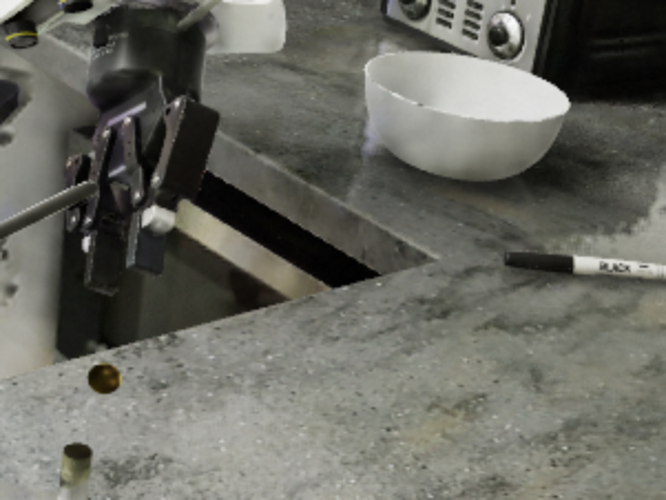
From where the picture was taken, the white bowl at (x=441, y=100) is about 116.0 centimetres away.
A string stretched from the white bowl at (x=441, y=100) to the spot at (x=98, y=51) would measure 39.1 centimetres.
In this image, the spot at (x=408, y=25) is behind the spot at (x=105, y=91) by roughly 58.4 centimetres.
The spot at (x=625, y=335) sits 85.2 centimetres from the camera.
